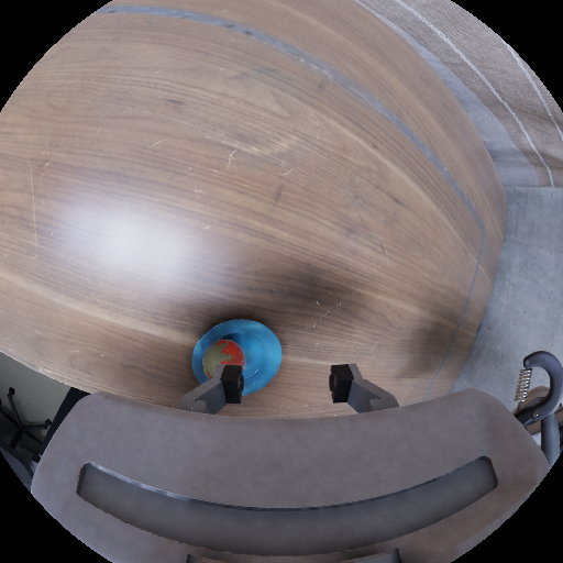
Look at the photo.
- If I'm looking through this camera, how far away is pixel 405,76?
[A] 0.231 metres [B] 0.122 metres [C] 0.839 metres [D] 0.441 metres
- A
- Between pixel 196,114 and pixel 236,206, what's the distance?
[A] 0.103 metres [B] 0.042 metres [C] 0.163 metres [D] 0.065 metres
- A
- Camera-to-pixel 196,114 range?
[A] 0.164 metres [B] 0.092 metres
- A
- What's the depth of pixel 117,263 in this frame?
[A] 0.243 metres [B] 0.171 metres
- B
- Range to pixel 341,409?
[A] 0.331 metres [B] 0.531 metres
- A
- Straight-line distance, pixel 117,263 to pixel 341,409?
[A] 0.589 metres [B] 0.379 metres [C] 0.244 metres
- B
